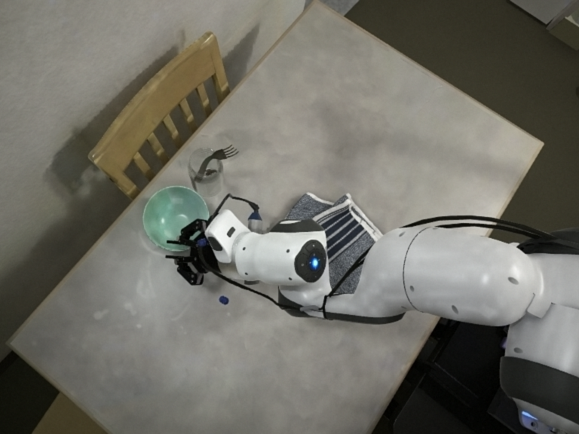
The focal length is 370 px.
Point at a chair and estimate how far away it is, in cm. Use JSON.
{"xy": [160, 93], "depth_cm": 84.8}
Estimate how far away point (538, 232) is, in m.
0.403
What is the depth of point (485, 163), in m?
0.948
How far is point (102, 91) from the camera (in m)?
0.826
